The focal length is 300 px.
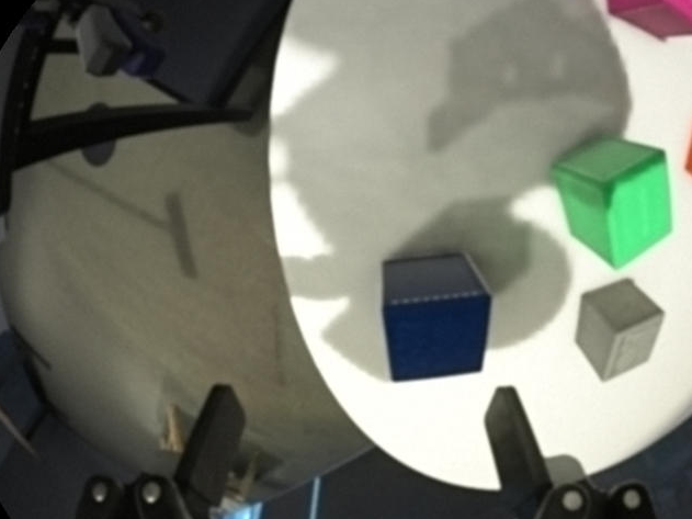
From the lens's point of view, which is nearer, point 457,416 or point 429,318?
point 429,318

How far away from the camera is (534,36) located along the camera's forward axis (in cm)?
11.1

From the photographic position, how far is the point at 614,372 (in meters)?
0.14

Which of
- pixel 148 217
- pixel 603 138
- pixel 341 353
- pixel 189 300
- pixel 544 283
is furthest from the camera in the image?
pixel 189 300

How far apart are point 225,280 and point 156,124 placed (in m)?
0.73

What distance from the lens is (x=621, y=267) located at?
11.0 cm

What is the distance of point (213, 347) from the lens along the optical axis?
48.31 inches

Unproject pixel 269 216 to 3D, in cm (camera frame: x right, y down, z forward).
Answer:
(-24.6, -13.7, 93.8)

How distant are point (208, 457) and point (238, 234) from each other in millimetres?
973

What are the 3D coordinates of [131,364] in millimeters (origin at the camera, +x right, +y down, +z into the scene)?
(-1290, 590, 1395)

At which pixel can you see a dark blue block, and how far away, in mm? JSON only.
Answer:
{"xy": [447, 324], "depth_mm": 133}

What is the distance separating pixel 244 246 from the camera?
99.2cm

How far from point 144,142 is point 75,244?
28.76 inches

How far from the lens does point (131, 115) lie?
329mm

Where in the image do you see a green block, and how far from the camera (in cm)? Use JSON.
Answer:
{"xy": [623, 188], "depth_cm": 9.4}

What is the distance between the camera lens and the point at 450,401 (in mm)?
234

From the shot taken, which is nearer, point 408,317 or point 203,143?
point 408,317

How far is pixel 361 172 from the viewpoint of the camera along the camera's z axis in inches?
6.23

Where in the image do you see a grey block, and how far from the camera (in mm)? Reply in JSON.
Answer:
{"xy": [622, 325], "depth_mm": 133}

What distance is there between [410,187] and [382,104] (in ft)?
0.16
